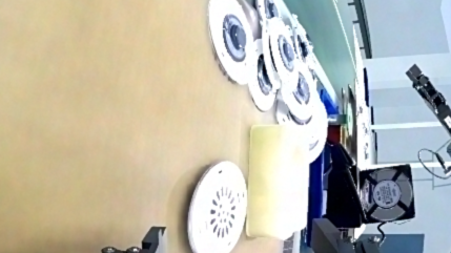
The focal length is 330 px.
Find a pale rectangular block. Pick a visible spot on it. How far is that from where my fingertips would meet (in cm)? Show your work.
Where the fingertips would meet: pixel (239, 238), depth ≈ 14.7 cm
Pale rectangular block: pixel (282, 188), depth ≈ 31.5 cm
Ahead = object depth − fingertip depth = 31.5 − 14.7 = 16.8 cm
Right of the fingertips ≈ 5.1 cm
Down from the fingertips ≈ 1.6 cm
Straight-line distance = √(ahead² + right² + down²) = √(16.8² + 5.1² + 1.6²) = 17.6 cm
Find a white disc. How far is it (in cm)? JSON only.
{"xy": [219, 217], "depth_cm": 25.6}
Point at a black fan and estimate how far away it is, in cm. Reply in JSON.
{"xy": [376, 184], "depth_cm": 63.1}
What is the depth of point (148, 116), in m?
0.205
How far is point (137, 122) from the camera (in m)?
0.195
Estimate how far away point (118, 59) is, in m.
0.183
